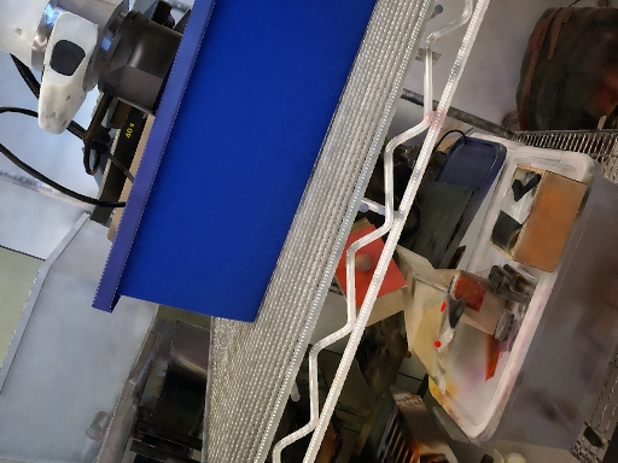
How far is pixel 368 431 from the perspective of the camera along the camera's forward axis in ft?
6.144

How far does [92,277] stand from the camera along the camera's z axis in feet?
4.577

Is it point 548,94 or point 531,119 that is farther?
point 531,119

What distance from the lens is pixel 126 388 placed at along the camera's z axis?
1.409 meters

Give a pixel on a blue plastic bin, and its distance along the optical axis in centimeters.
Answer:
(268, 53), 56.4 centimeters

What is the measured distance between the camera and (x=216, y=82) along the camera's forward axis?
56.3cm

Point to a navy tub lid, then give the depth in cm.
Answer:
(484, 166), 130.0 cm

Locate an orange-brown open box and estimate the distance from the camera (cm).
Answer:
(541, 242), 96.9 cm

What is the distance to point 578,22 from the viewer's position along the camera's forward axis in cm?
161.4

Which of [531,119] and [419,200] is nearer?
[419,200]

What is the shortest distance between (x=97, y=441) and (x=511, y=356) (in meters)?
0.863

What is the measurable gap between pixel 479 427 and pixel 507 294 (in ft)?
0.666

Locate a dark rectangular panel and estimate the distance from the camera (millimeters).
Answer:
[444, 199], 1401 millimeters

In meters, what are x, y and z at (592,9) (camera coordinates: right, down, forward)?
(0.649, -0.510, 1.619)

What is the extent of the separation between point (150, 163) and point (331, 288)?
1205 millimetres

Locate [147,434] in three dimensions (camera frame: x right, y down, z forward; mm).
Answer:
(-314, 397, 1377)

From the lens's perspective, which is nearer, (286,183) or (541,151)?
(286,183)

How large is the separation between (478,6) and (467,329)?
35.78 inches

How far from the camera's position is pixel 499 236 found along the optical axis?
3.424 feet

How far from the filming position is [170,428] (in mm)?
1379

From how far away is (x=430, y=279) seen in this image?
1.069m
